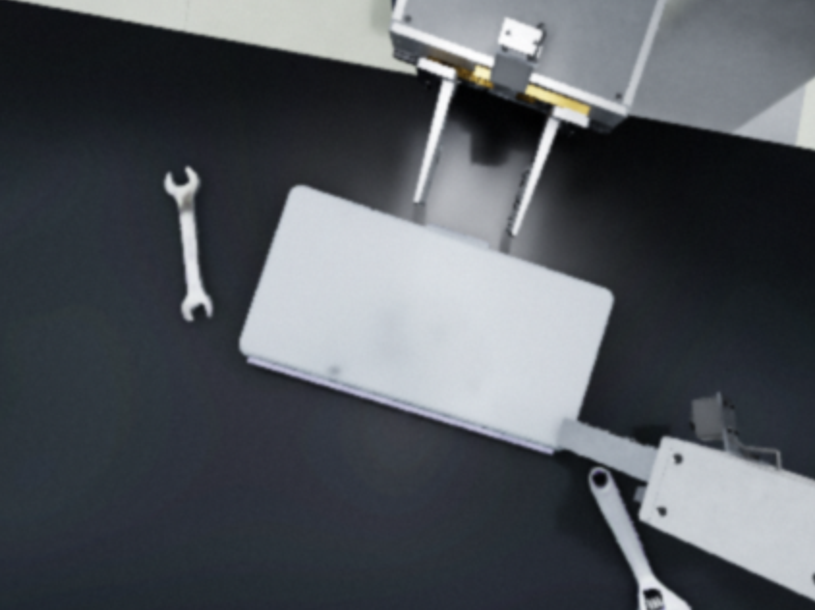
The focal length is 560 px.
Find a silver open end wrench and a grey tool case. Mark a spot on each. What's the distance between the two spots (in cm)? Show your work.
Silver open end wrench: pixel (188, 228), depth ≈ 40.0 cm
Grey tool case: pixel (354, 321), depth ≈ 38.0 cm
Offset across the image ≈ 14.1 cm
Depth offset = 40.0 - 38.0 = 2.0 cm
Distance = √(offset across the image² + depth offset²) = √(14.1² + 2.0²) = 14.2 cm
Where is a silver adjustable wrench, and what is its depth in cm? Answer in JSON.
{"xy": [607, 493], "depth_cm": 43.2}
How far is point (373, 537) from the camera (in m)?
0.417
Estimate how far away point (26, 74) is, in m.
0.393
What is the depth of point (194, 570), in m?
0.403
